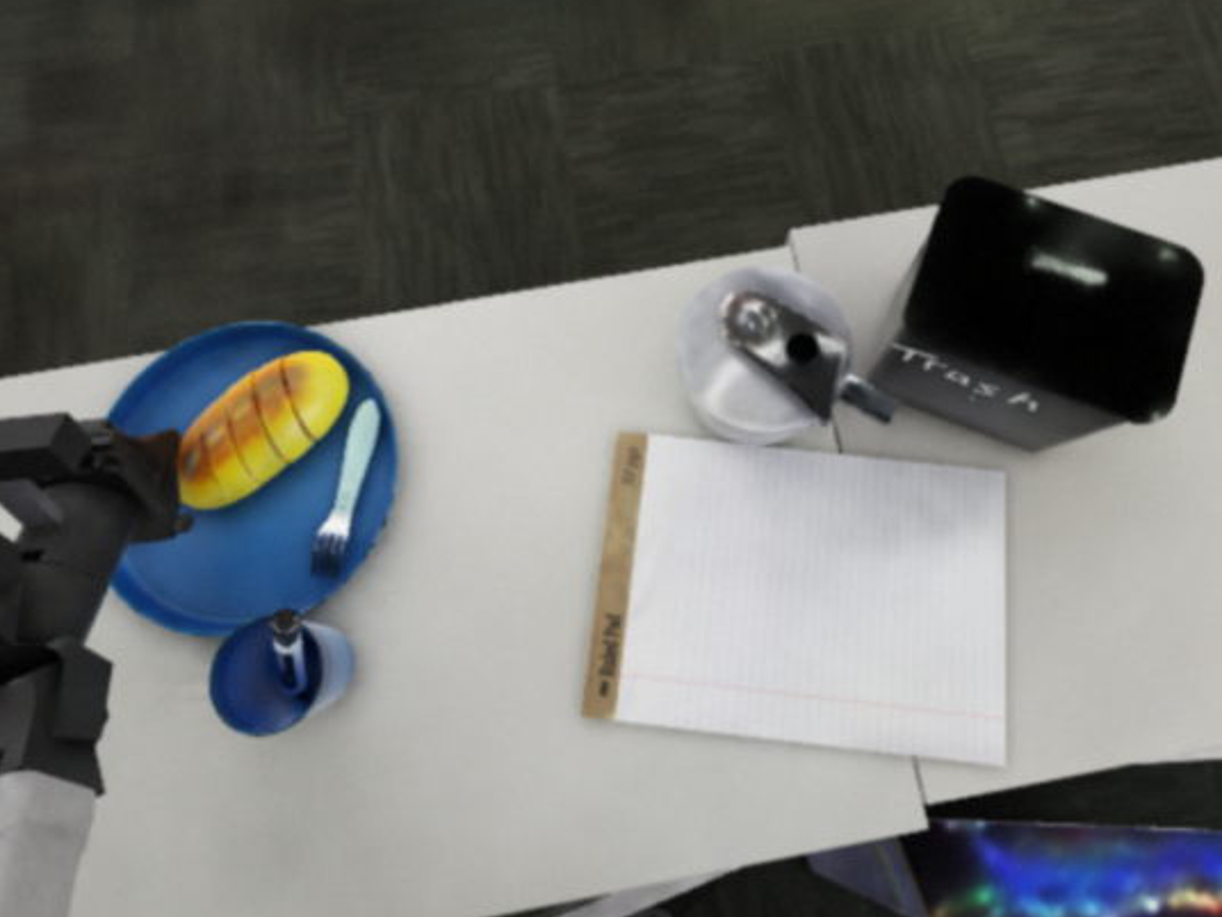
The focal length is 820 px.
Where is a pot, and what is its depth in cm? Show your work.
Location: (762, 375)
Edges: (717, 278), (810, 424)
Size in pixels = sqrt((810 - 717)^2 + (424 - 278)^2) = 173 px
True size ≈ 12.6 cm
Distance from the camera = focal length * true size / size in pixels = 820 * 12.6 / 173 = 59.7 cm
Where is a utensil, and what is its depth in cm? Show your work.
Location: (343, 509)
Edges: (320, 577), (371, 399)
Size in pixels = sqrt((371 - 320)^2 + (577 - 399)^2) = 185 px
True size ≈ 14.1 cm
Distance from the camera = focal length * true size / size in pixels = 820 * 14.1 / 185 = 62.5 cm
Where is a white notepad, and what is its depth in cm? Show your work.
Location: (799, 635)
Edges: (597, 573), (1005, 619)
Size in pixels = sqrt((1005 - 597)^2 + (619 - 573)^2) = 411 px
True size ≈ 31.1 cm
Distance from the camera = focal length * true size / size in pixels = 820 * 31.1 / 411 = 62.0 cm
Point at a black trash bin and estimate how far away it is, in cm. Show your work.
Location: (1079, 318)
Edges: (903, 279), (1183, 375)
Size in pixels = sqrt((1183 - 903)^2 + (375 - 279)^2) = 296 px
True size ≈ 18.9 cm
Distance from the camera = focal length * true size / size in pixels = 820 * 18.9 / 296 = 52.4 cm
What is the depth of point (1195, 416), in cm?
67.2
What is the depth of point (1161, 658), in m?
0.620
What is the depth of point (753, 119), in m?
1.951
